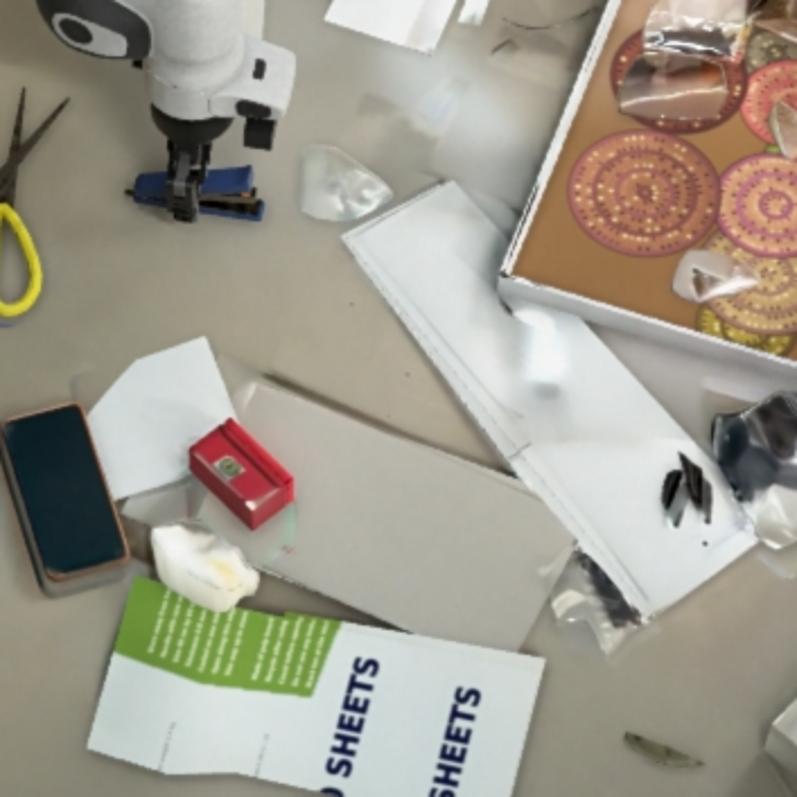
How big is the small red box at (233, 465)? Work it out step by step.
Actual size ≈ 9.4 cm
Edges: (203, 435), (279, 512)
Size in pixels = √((279 − 203)² + (512 − 435)²) = 108 px
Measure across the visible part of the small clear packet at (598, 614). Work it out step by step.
Actual size ≈ 8.3 cm
Edges: (562, 573), (622, 642)
Size in pixels = √((622 − 562)² + (642 − 573)²) = 91 px
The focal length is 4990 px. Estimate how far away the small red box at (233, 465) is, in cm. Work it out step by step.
Distance from the camera = focal length × actual size ÷ size in pixels = 4990 × 9.4 ÷ 108 = 434.3 cm
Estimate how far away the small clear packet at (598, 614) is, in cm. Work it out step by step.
Distance from the camera = focal length × actual size ÷ size in pixels = 4990 × 8.3 ÷ 91 = 455.1 cm
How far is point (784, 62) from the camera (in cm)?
461.0
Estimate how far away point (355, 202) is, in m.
4.513
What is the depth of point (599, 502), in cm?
434.6
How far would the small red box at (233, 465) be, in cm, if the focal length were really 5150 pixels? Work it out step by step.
Distance from the camera = focal length × actual size ÷ size in pixels = 5150 × 9.4 ÷ 108 = 448.2 cm
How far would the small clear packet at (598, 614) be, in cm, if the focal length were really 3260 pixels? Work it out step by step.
Distance from the camera = focal length × actual size ÷ size in pixels = 3260 × 8.3 ÷ 91 = 297.3 cm
